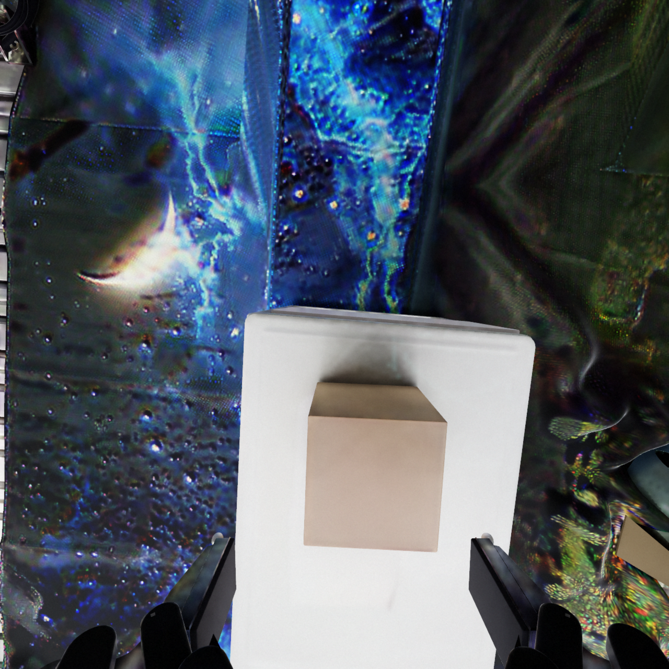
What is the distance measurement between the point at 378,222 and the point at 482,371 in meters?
0.24

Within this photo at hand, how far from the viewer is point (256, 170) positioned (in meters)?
0.39

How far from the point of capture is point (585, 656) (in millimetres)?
90

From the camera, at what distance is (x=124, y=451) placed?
426 millimetres

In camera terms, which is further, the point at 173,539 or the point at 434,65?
the point at 173,539

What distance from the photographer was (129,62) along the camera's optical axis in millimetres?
380

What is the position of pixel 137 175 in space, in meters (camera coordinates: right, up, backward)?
(-0.213, 0.172, -0.392)

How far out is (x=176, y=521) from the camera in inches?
17.08

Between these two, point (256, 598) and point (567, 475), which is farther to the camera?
point (567, 475)

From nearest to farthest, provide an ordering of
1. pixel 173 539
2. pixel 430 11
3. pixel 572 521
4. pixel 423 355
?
pixel 423 355 → pixel 430 11 → pixel 572 521 → pixel 173 539

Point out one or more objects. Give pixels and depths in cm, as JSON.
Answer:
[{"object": "light brown block", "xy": [401, 466], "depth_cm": 15.3}]

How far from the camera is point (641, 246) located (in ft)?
1.29

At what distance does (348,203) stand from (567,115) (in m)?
0.24

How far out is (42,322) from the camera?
411mm

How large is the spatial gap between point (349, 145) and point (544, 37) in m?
0.22

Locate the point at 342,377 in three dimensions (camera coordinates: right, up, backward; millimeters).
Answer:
(4, -25, -211)

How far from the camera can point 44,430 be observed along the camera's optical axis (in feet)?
1.39

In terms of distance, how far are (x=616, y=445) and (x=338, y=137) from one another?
0.44m
